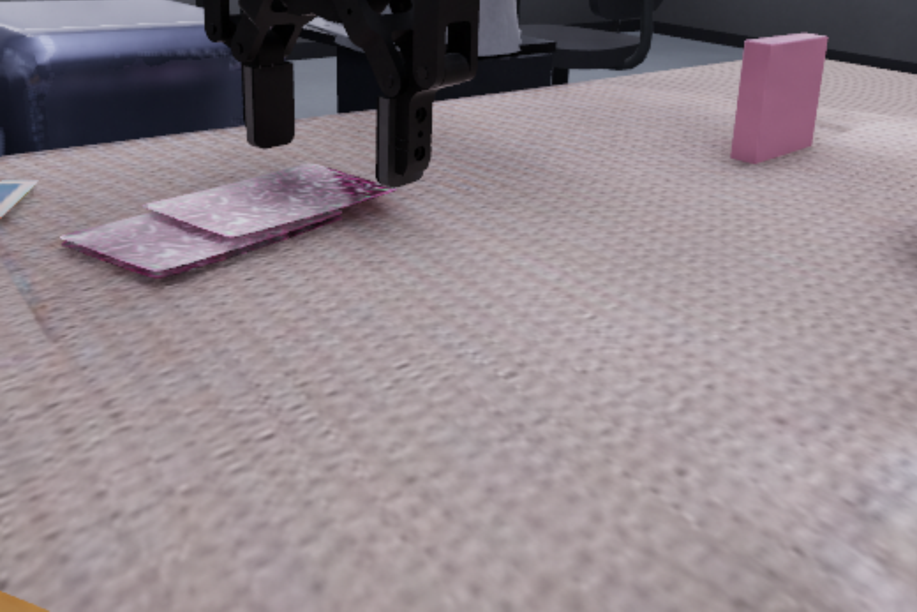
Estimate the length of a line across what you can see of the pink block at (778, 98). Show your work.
Physical size ≈ 6.9 cm
Edge pixels: (771, 158), (786, 35)
Apparent size = √((786 − 771)² + (158 − 35)²) = 124 px
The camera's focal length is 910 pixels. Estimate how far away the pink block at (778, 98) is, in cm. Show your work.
Distance from the camera = focal length × physical size ÷ apparent size = 910 × 6.9 ÷ 124 = 50.6 cm
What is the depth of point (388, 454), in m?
0.22
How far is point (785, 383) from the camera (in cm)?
26.9
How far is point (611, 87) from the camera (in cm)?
70.1
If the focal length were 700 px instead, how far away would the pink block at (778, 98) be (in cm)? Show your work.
Distance from the camera = focal length × physical size ÷ apparent size = 700 × 6.9 ÷ 124 = 39.0 cm
